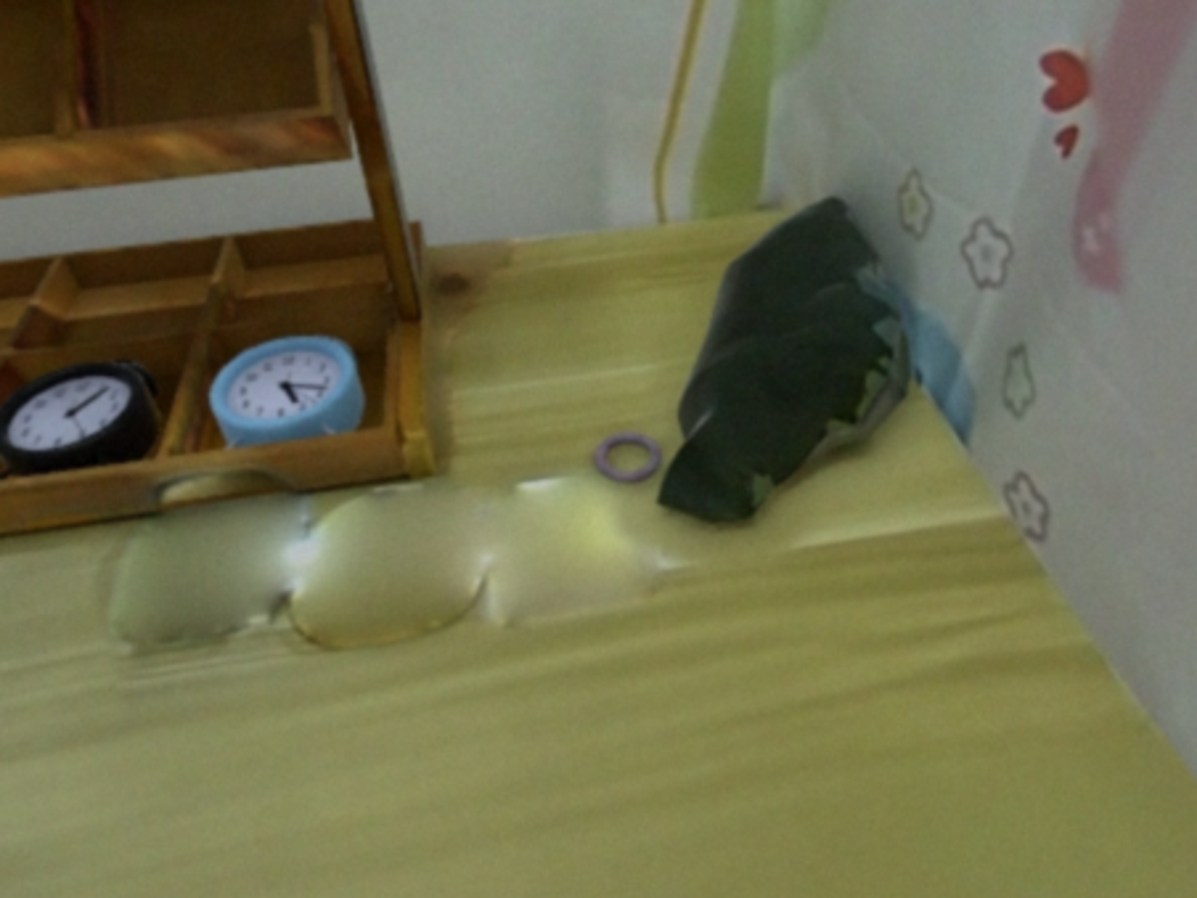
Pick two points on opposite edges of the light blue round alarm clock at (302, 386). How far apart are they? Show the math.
Actual span ≈ 8.9 cm
Endpoints: (209, 400), (359, 379)
Apparent span = √((359 − 209)² + (400 − 379)²) = 151 px
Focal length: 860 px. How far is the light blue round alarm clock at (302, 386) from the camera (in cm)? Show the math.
Distance from the camera = focal length × actual span ÷ apparent span = 860 × 8.9 ÷ 151 = 50.7 cm
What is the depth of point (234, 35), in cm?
49.1
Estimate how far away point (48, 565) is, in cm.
48.7
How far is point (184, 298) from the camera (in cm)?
67.0
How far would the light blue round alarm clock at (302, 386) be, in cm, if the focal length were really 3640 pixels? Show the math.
Distance from the camera = focal length × actual span ÷ apparent span = 3640 × 8.9 ÷ 151 = 214.5 cm
